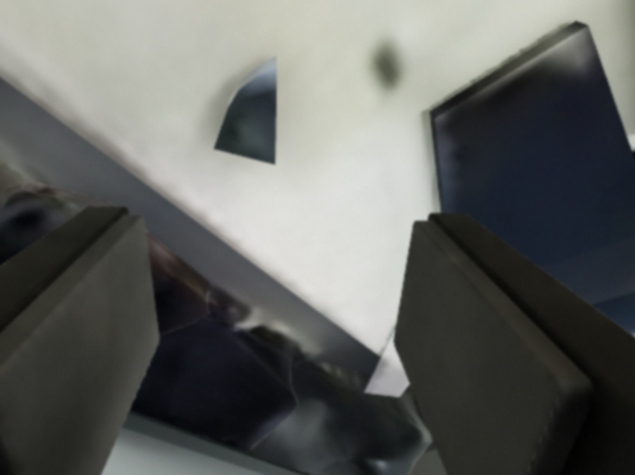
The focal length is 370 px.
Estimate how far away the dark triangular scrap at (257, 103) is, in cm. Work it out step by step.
Actual size ≈ 2.7 cm
Endpoints: (244, 156), (268, 60)
Apparent size = √((268 − 244)² + (156 − 60)²) = 99 px
Depth = focal length × actual size ÷ apparent size = 370 × 2.7 ÷ 99 = 10.1 cm
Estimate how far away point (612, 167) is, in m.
0.115
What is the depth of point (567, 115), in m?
0.103
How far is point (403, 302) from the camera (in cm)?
6.7
